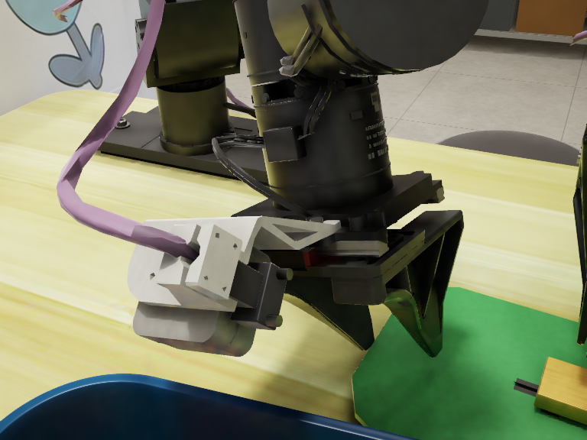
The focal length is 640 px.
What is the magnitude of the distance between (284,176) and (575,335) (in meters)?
0.21

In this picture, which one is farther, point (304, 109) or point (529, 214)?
point (529, 214)

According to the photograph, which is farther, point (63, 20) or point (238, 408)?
point (63, 20)

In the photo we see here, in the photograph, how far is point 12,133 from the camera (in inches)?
26.39

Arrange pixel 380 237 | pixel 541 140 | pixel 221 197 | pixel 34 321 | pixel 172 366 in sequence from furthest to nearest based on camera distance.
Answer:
pixel 541 140
pixel 221 197
pixel 34 321
pixel 172 366
pixel 380 237

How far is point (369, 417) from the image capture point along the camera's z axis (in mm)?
323

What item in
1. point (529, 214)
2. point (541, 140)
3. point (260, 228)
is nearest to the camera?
point (260, 228)

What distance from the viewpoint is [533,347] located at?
0.36 metres

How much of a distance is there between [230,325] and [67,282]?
25.9 centimetres

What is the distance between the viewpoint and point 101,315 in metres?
0.41

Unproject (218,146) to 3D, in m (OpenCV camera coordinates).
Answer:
(-0.030, -0.030, 0.259)

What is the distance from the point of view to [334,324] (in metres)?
0.34

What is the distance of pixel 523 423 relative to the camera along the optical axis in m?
0.32

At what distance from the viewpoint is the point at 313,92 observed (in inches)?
10.34

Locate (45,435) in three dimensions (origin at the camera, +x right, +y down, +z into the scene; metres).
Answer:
(-0.107, 0.093, 0.275)

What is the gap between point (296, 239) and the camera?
0.789 feet

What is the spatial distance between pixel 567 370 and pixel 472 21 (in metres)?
0.21

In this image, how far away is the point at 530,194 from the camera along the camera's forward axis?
0.53 metres

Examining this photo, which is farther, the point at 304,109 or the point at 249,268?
the point at 304,109

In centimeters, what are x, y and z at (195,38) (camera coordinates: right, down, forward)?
(-7.7, -14.2, 50.1)

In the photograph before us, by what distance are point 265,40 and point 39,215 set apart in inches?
13.15

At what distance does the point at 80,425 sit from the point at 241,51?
0.35 metres

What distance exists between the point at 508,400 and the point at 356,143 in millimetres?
163
